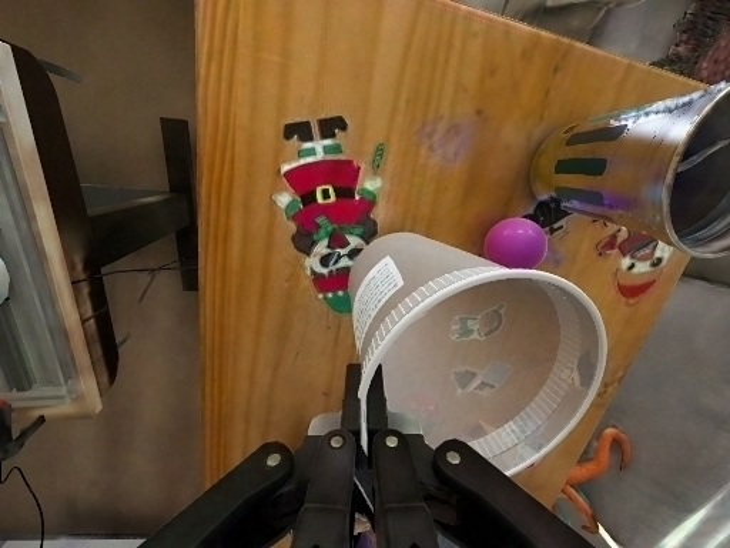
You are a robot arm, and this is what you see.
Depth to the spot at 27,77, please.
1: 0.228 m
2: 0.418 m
2
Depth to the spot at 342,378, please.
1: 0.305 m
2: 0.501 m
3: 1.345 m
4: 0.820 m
1
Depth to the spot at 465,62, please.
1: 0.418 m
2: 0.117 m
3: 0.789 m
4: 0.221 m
4
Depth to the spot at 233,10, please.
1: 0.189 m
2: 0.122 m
1
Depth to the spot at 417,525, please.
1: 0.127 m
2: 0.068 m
2
